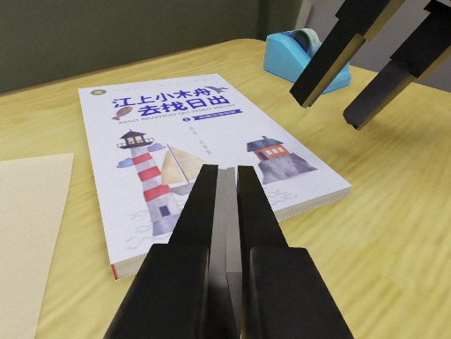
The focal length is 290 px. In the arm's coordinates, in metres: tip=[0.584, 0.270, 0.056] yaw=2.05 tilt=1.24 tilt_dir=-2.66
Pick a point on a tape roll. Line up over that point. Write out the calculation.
Tape roll: at (309, 46)
Spot straight below the gripper: (221, 321)
Gap right in the picture ≈ 0.088 m
Gap up in the picture ≈ 0.279 m
Picture right, in the arm's axes = (cos(yaw), sin(yaw)) = (cos(2.05), sin(2.05)) = (-0.461, 0.887)
Picture up, in the arm's axes = (-sin(yaw), cos(yaw)) = (-0.887, -0.461)
Move = gap right * picture right + gap up * picture up = 0.088 * (-0.461, 0.887) + 0.279 * (-0.887, -0.461) = (-0.288, -0.051) m
New position = tip + move = (0.584, 0.270) + (-0.288, -0.051) = (0.296, 0.219) m
Distance to move = sqrt((-0.288)^2 + (-0.051)^2) = 0.292 m
Already lined up (within 0.02 m)? 0.292 >= 0.02, so no
